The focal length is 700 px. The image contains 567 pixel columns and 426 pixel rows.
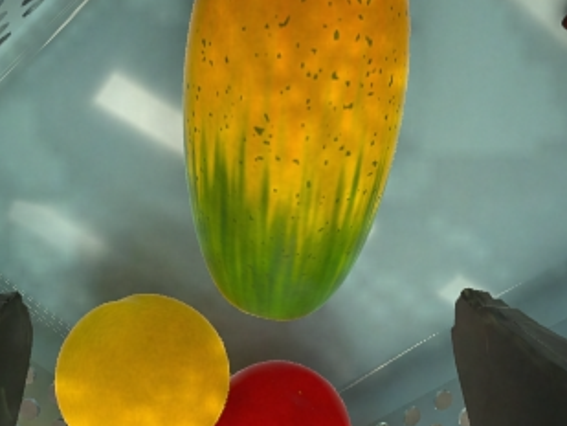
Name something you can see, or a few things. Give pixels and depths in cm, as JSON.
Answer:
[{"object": "yellow round fruit", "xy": [140, 349], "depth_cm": 22.2}]

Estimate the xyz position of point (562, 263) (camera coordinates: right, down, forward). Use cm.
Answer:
(10.4, 1.9, 26.4)

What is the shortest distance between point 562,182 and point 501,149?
26 mm

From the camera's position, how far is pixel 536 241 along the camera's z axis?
10.10 inches

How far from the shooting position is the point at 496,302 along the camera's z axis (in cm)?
13.6

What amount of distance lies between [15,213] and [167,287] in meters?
0.061

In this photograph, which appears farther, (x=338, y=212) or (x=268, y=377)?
(x=268, y=377)

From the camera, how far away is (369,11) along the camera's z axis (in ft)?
0.519

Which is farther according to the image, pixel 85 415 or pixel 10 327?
pixel 85 415

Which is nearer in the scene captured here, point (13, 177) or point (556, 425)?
point (556, 425)

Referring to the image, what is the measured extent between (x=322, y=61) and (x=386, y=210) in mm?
100

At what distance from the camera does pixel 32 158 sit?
234mm

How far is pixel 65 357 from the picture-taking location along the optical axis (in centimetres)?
23.3

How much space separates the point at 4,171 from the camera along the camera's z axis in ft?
0.777

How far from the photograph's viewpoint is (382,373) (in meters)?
0.292

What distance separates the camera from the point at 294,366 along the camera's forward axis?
0.876 ft

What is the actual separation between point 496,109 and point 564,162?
0.033m

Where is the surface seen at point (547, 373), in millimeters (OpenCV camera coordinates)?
(39, 24, 104)
